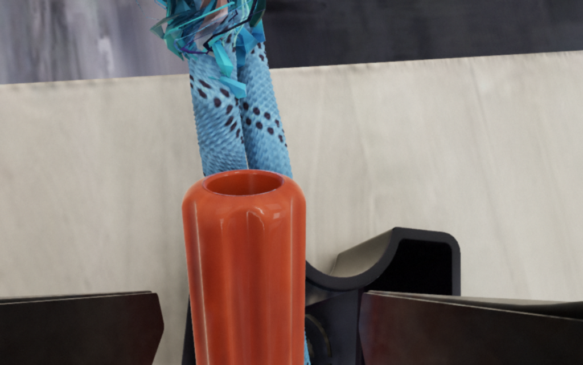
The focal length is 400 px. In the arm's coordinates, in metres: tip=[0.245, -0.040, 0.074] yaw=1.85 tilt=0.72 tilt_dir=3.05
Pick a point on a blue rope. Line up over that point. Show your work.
Blue rope: at (220, 88)
Where the gripper would land: (240, 296)
Offset right in the image ~ -0.011 m
Offset up in the image ~ 0.053 m
Image right, in the arm's axes = (cos(yaw), sin(yaw)) = (cos(1.85), sin(1.85)) = (-0.276, 0.961)
Image up, in the arm's axes = (-sin(yaw), cos(yaw)) = (-0.961, -0.276)
Move = offset right * image right + offset up * image up = -0.011 * (-0.276, 0.961) + 0.053 * (-0.961, -0.276) = (-0.048, -0.025) m
New position = tip + move = (0.245, -0.040) + (-0.048, -0.025) = (0.197, -0.065) m
Distance to move = sqrt((-0.048)**2 + (-0.025)**2) = 0.054 m
Already lined up (within 0.02 m)? 0.054 >= 0.02, so no
